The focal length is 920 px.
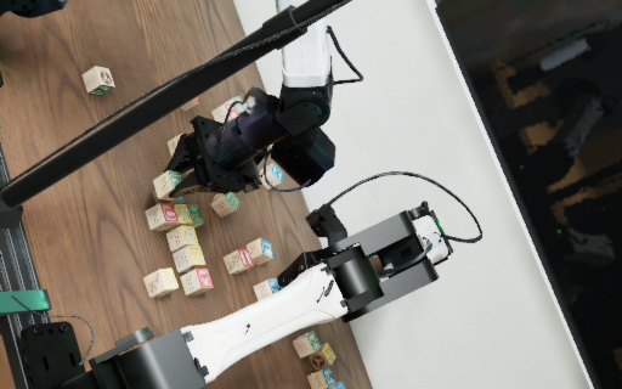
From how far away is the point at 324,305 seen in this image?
1045 millimetres

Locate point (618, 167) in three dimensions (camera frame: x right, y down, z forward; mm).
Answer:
(504, -45, 1509)

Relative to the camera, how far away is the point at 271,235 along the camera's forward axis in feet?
5.246

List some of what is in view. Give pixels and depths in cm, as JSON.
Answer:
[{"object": "block", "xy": [157, 286], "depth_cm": 125.0}]

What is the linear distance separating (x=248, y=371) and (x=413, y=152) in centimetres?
51.9

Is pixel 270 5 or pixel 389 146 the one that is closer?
pixel 389 146

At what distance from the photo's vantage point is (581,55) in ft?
5.079

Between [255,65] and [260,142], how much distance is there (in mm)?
676

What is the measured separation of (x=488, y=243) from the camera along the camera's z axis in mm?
1575

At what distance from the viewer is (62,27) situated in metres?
1.351

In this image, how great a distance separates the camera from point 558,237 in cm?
155.2

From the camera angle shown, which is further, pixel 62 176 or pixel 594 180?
pixel 594 180

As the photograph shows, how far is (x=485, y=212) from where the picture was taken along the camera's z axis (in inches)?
62.24

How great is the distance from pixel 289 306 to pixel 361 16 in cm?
83.8

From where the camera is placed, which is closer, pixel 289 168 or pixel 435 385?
pixel 289 168

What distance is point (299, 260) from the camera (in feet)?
4.577

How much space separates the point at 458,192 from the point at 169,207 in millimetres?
538

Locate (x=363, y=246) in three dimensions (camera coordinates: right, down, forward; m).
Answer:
(0.062, 0.060, 1.076)
